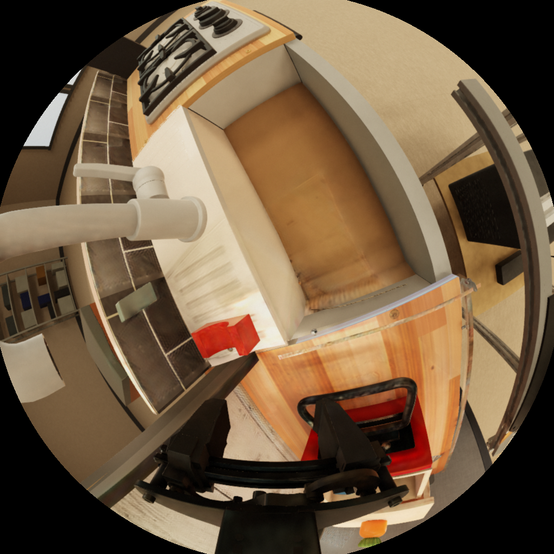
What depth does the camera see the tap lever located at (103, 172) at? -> approximately 11 centimetres
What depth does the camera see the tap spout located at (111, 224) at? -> approximately 10 centimetres
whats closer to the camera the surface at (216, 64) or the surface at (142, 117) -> the surface at (216, 64)
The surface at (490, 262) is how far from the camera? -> approximately 32 centimetres
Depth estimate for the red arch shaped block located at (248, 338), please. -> approximately 17 centimetres
